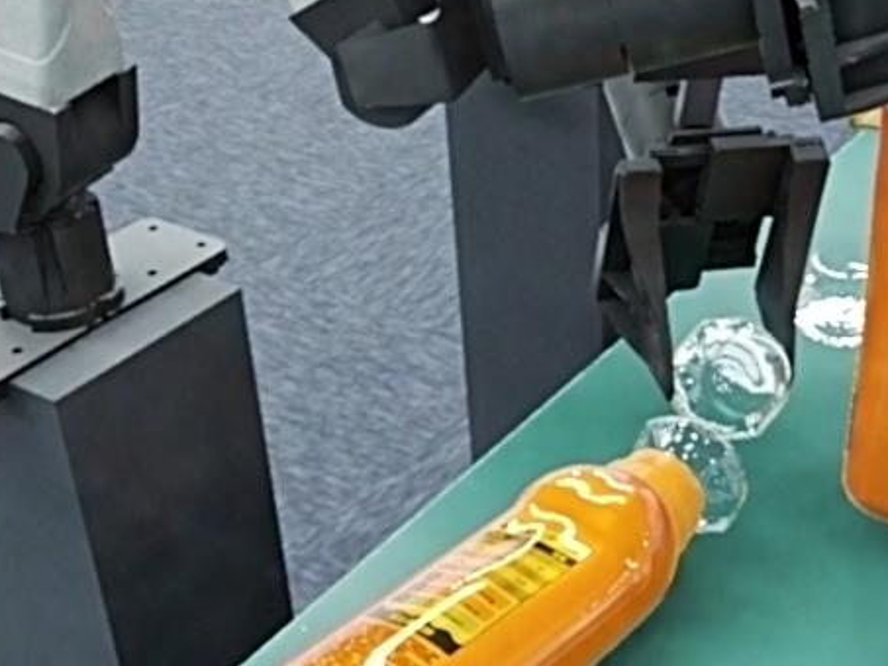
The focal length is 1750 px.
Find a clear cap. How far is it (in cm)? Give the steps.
Pixel: (728, 377)
Endpoints: (731, 317), (731, 438)
Size in pixels = 438 - 317 = 121 px
Real size ~ 6.3 cm
Distance from the camera = focal length * real size / size in pixels = 1750 * 6.3 / 121 = 91.1 cm
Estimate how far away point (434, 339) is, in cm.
251.1
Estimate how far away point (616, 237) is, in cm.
91.8
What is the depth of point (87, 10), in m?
0.847
